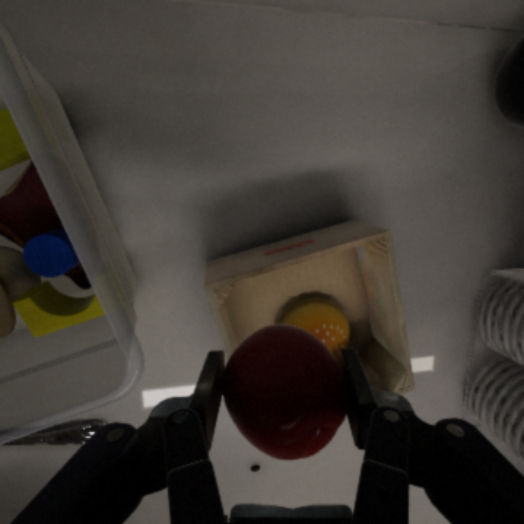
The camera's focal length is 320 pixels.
The direct distance between the toy tomato at (x=307, y=396) and the toy yellow arch at (x=41, y=317) works out to 20 centimeters.
The real width of the toy tomato is roughly 5 centimeters.
